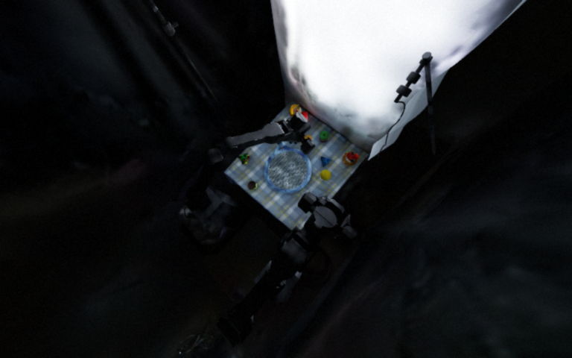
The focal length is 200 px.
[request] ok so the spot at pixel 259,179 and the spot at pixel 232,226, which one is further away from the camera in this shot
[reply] The spot at pixel 232,226.
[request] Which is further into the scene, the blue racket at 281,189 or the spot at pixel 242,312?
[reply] The blue racket at 281,189.
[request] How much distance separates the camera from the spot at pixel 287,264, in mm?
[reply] ~454 mm.
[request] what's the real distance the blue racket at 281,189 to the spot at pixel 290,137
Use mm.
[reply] ~252 mm.
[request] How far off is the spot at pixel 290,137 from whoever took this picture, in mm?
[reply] ~846 mm.
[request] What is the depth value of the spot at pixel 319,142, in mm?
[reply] ~1018 mm.
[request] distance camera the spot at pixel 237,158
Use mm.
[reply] ~1052 mm.
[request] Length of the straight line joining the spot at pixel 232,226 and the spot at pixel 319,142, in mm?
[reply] ~778 mm.
